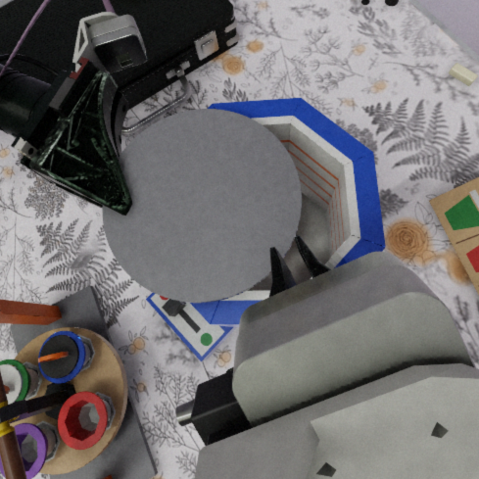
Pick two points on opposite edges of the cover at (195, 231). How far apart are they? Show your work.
Actual span ~ 15.8 cm
Edge pixels: (173, 299), (234, 112)
Span in the image = sqrt((234 - 173)**2 + (299 - 112)**2) = 197 px
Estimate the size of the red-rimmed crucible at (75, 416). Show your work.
Actual span ~ 4.5 cm
Edge pixels: (60, 409), (104, 431)
Span in the image = sqrt((104 - 60)**2 + (431 - 409)**2) = 49 px
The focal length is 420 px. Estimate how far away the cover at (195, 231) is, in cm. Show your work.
Depth = focal length * actual span / span in the image = 420 * 15.8 / 197 = 33.7 cm
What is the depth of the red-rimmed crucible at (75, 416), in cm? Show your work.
Depth = focal length * actual span / span in the image = 420 * 4.5 / 49 = 38.6 cm
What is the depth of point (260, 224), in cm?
31.8
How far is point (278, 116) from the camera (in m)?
0.353
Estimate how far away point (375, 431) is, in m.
0.070
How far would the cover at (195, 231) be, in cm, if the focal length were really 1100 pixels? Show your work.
Depth = focal length * actual span / span in the image = 1100 * 15.8 / 197 = 88.2 cm
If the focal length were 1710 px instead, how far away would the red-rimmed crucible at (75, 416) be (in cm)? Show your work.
Depth = focal length * actual span / span in the image = 1710 * 4.5 / 49 = 157.0 cm
